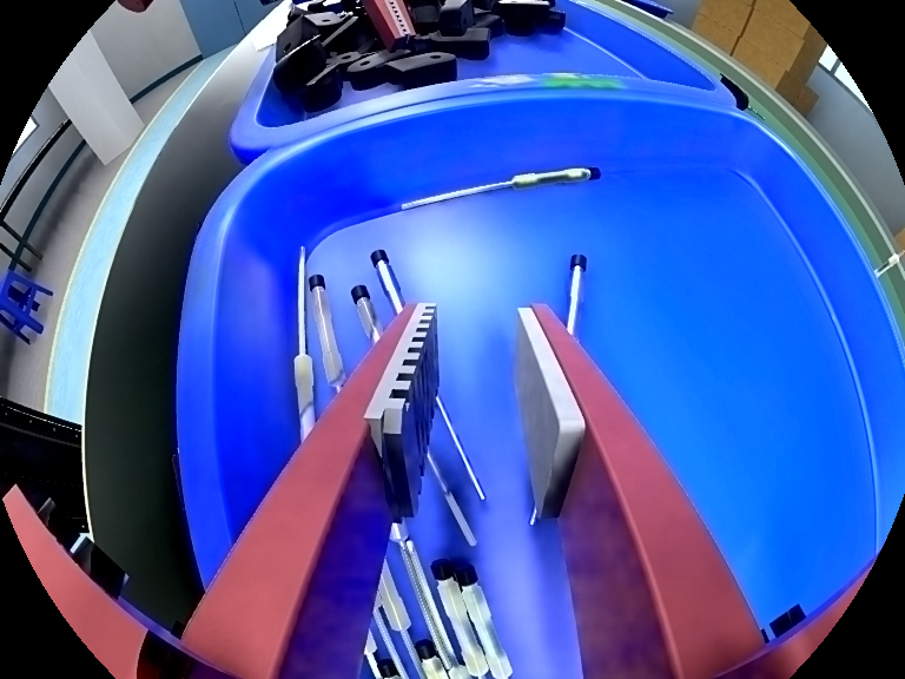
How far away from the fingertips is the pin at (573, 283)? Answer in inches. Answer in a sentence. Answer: Distance from the claw tips to the pin at (573, 283) is estimated at 1.9 inches.
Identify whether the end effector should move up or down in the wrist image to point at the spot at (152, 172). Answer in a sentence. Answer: As shown by the wrist cam, the gripper reaches the spot at (152, 172) in aim by moving up.
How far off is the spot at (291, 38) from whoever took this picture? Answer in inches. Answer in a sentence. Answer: The spot at (291, 38) has a depth from the camera of 5.3 inches.
